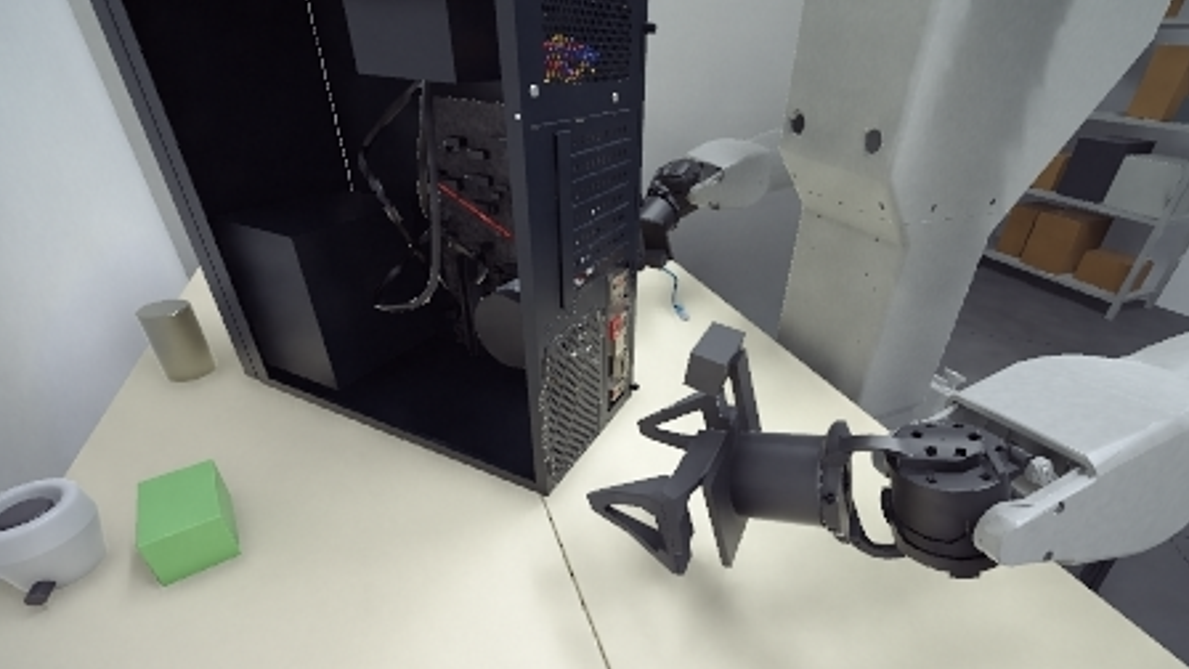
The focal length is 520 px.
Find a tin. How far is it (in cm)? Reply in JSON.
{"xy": [184, 330], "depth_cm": 60.6}
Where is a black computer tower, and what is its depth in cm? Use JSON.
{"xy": [402, 314], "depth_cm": 65.3}
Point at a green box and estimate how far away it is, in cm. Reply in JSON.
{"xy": [179, 513], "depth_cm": 40.5}
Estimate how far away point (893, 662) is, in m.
0.382
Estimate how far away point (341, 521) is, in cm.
46.4
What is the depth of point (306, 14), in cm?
57.8
